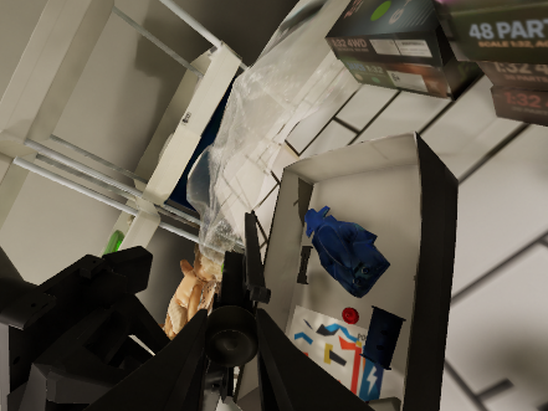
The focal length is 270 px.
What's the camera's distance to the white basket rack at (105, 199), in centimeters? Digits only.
42.4
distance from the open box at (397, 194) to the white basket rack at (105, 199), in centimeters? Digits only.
43.6
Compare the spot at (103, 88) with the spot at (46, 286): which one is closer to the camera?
spot at (46, 286)
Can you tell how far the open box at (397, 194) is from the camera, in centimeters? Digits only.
25.5
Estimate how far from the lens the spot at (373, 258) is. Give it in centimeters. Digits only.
23.6
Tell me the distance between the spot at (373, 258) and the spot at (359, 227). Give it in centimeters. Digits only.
3.5
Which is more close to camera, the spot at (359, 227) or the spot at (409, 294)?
spot at (409, 294)
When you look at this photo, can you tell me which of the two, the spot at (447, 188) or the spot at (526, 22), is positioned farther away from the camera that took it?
spot at (447, 188)
